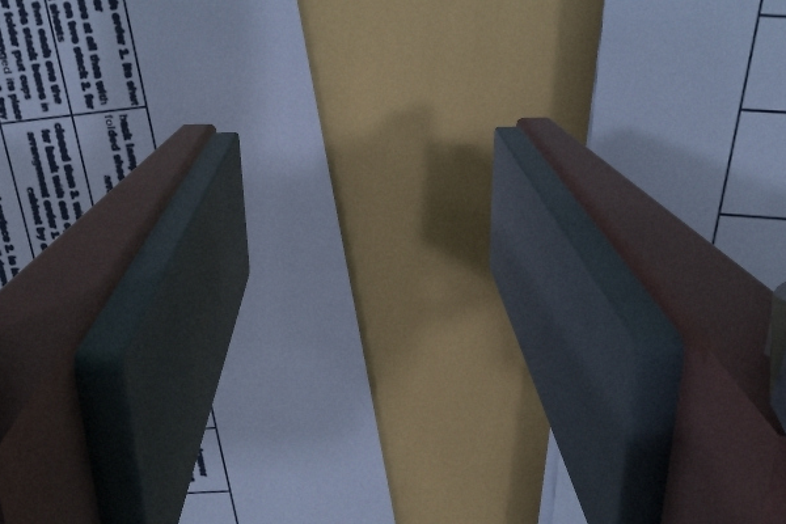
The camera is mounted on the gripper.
lateral correction for the surface at 548,60 ... right
gripper lateral delta to the surface at 506,426 (millimeters) ... 29 right
the surface at 506,426 vertical alignment error from the tool axis, hand camera (millimeters) ... 65 down
